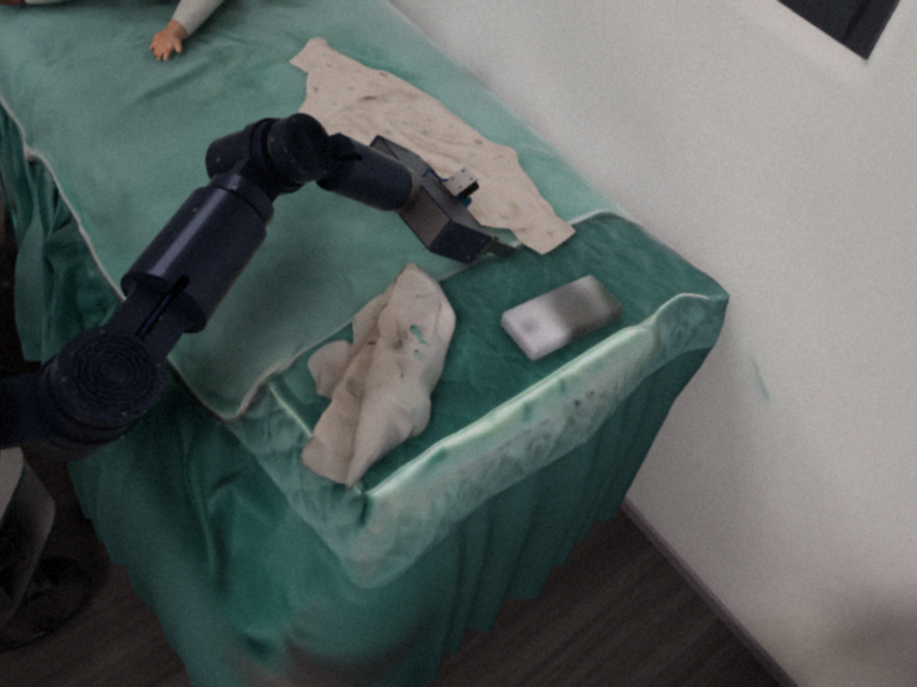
From the image, estimate how long the crumpled baby garment really is. (in mm) -> 226 millimetres.
I'm trying to figure out if the baby doll near (180, 19) or the crumpled baby garment is closer to the camera. Which? -> The crumpled baby garment.
